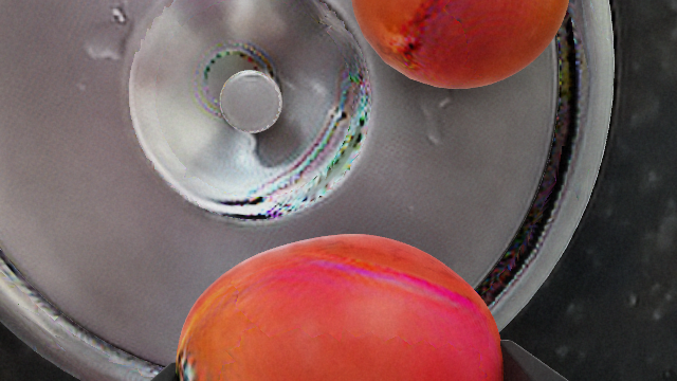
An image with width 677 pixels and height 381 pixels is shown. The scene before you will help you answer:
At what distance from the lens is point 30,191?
0.174m

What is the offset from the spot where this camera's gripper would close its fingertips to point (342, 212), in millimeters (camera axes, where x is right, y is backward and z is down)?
(1, -62, -31)

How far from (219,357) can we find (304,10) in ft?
0.379

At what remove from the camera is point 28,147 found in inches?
6.73

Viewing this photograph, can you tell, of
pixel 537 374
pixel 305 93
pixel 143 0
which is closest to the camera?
pixel 537 374

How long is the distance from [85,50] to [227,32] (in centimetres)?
4.3

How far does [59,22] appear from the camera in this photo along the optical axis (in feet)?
0.536

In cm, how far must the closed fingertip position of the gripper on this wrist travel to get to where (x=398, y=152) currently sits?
7.9

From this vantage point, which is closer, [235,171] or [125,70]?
[125,70]

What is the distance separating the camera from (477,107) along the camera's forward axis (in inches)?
6.69

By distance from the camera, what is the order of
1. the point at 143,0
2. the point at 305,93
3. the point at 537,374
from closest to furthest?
the point at 537,374
the point at 143,0
the point at 305,93

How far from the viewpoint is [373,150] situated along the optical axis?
0.172 meters

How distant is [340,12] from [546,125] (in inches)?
2.86

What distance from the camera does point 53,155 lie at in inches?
6.74

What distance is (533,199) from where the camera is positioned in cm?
17.8

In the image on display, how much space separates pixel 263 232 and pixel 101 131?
5.8cm

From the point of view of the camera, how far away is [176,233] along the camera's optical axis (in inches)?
6.96

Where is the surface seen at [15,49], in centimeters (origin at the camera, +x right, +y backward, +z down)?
(-9.6, -16.5, -4.2)

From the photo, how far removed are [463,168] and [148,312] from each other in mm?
112

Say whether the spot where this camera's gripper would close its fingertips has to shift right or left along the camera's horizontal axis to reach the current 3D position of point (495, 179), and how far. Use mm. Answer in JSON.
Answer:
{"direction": "right", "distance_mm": 49}

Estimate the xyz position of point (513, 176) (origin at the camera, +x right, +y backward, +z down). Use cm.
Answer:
(5.5, -17.5, -0.5)

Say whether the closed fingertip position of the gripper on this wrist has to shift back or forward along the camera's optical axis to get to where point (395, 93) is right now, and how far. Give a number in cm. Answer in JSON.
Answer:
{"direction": "forward", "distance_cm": 5.5}

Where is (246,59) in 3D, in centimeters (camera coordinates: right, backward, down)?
(-3.0, -18.3, -4.3)

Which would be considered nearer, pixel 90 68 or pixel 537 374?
pixel 537 374

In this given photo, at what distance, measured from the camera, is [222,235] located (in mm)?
177

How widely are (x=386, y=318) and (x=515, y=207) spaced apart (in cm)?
10.2
